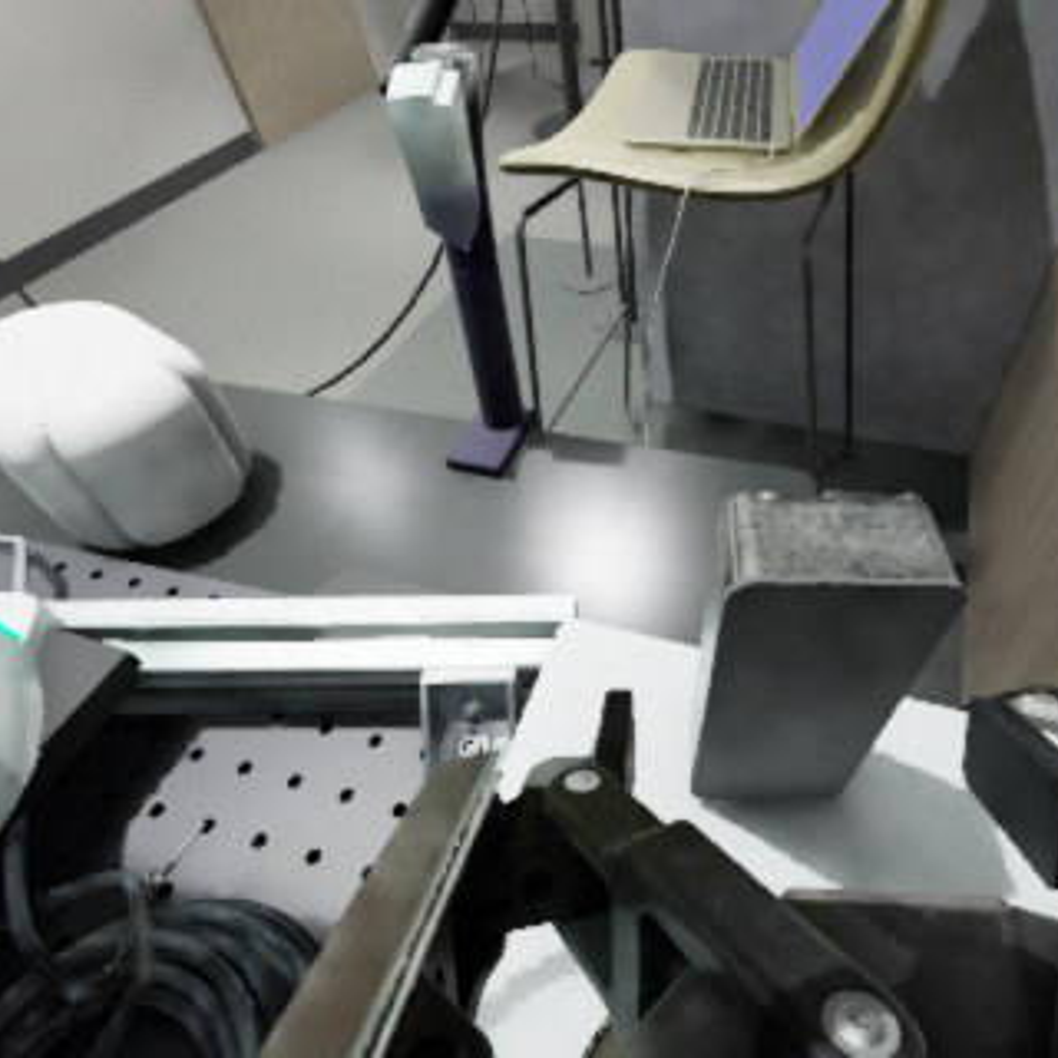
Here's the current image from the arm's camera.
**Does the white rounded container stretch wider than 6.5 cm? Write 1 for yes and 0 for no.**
1

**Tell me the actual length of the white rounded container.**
approximately 16.5 cm

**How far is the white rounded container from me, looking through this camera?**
approximately 33.2 cm

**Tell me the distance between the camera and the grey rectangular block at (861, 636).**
approximately 15.5 cm

